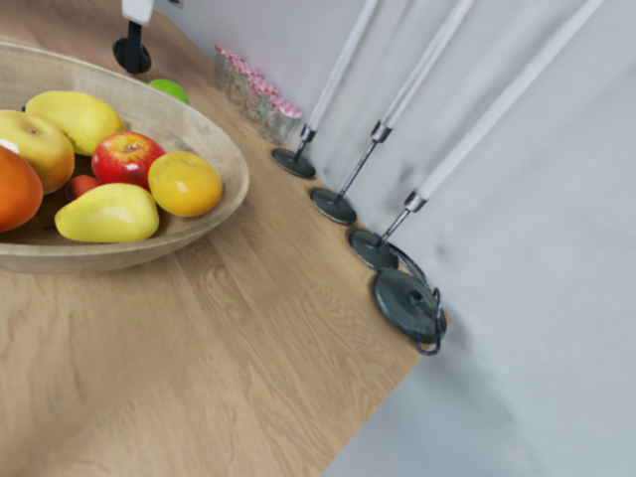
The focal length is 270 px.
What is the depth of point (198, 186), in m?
0.272
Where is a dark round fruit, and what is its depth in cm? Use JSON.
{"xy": [122, 42], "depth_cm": 53.2}
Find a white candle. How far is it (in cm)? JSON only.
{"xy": [471, 134], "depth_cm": 39.8}
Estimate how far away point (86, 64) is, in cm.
33.3
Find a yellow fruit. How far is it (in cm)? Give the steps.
Location: (100, 220)
Opposite edges: (101, 186), (101, 242)
Apparent size = 242 - 186 = 56 px
Actual size ≈ 5.3 cm
Distance = focal length * actual size / apparent size = 270 * 5.3 / 56 = 25.6 cm
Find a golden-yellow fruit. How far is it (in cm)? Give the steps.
Location: (175, 178)
Opposite edges: (184, 152), (184, 216)
Apparent size = 216 - 152 = 64 px
Actual size ≈ 6.8 cm
Distance = focal length * actual size / apparent size = 270 * 6.8 / 64 = 28.7 cm
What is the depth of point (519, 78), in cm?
35.3
